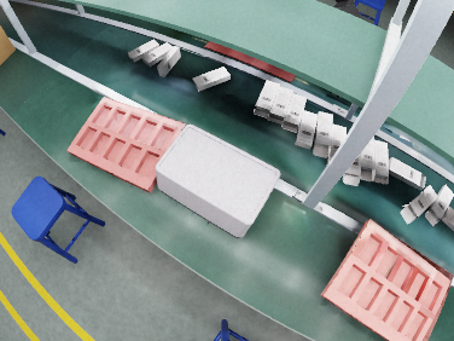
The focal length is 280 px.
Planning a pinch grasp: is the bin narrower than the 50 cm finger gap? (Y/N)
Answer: Y
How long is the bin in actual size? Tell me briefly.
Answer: I'd put the bin at 36.1 cm.
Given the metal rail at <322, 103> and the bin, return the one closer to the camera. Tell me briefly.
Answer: It looks like the bin is nearer.
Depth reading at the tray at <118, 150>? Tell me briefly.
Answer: The depth is 103.1 cm.
